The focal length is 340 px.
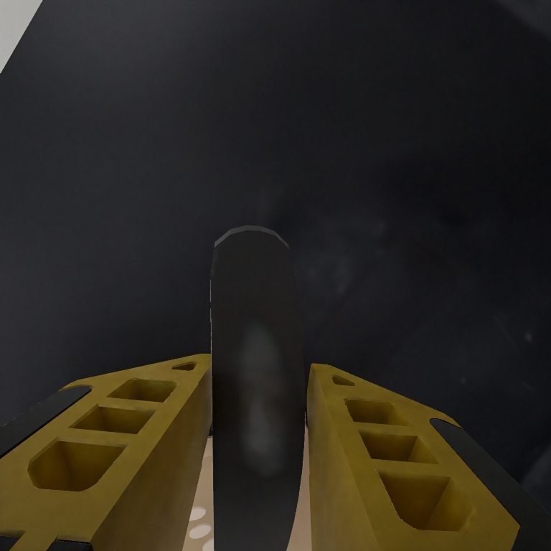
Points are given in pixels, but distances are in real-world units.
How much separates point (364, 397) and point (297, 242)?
0.083 meters

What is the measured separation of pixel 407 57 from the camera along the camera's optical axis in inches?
5.45

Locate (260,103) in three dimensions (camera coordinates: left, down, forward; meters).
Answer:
(0.006, -0.071, 0.139)

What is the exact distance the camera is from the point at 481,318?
0.149 meters

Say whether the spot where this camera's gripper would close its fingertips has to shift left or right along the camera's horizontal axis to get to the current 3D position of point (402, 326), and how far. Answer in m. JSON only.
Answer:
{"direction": "right", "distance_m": 0.060}

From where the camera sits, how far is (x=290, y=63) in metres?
0.138

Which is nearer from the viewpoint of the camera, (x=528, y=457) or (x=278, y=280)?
(x=278, y=280)

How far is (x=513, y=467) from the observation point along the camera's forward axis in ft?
0.512

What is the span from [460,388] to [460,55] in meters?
0.143

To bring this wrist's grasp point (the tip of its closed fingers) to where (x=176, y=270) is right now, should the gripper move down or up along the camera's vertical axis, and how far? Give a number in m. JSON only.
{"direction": "up", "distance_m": 0.031}

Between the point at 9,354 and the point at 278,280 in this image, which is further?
the point at 9,354

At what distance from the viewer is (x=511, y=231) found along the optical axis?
0.146 meters

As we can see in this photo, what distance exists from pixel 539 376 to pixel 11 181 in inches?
9.68

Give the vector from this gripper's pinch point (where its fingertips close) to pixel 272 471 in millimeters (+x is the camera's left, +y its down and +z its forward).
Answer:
(-3, 32, 5)

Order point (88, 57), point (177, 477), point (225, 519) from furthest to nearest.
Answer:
point (88, 57)
point (225, 519)
point (177, 477)

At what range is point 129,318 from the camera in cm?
14.7

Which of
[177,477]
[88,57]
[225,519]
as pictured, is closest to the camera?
[177,477]

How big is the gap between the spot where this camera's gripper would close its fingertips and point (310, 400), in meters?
0.015

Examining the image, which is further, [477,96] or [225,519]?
[477,96]

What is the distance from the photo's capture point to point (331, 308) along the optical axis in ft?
0.485

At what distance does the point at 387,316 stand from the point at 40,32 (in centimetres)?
18.5

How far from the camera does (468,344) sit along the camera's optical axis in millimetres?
150

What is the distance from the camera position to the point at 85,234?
5.65 inches

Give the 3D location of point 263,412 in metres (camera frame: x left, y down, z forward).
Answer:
(0.003, 0.038, 0.092)

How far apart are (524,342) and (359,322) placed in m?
0.075

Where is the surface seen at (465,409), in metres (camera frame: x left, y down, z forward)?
(-0.087, 0.061, 0.153)

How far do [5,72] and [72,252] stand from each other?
0.077m
